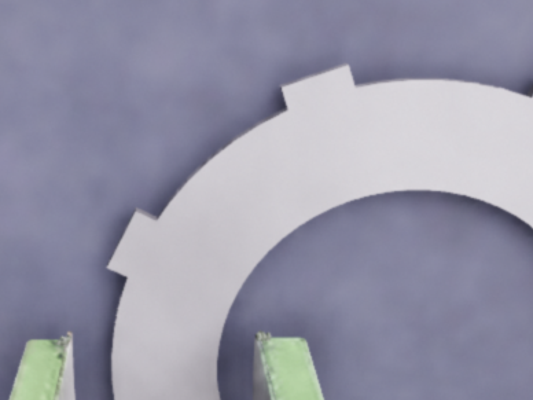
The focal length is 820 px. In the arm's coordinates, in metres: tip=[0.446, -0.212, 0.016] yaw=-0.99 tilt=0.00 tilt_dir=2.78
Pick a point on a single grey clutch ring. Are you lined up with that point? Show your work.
Single grey clutch ring: at (279, 168)
Spot straight below the gripper: (164, 373)
Error right in the image ≈ 0.019 m
Error up in the image ≈ 0.036 m
Image right, in the arm's axes = (cos(yaw), sin(yaw)) = (cos(-0.99), sin(-0.99)) = (0.549, -0.836)
Image up, in the arm's axes = (-sin(yaw), cos(yaw)) = (0.836, 0.549)
Move = error right × image right + error up × image up = 0.019 × (0.549, -0.836) + 0.036 × (0.836, 0.549) = (0.041, 0.004) m
Target = tip + move = (0.446, -0.212) + (0.041, 0.004) = (0.487, -0.208) m
Length of the move = √(0.041² + 0.004²) = 0.041 m
Lined up (within 0.02 m)? 0.041 ≥ 0.02, so no
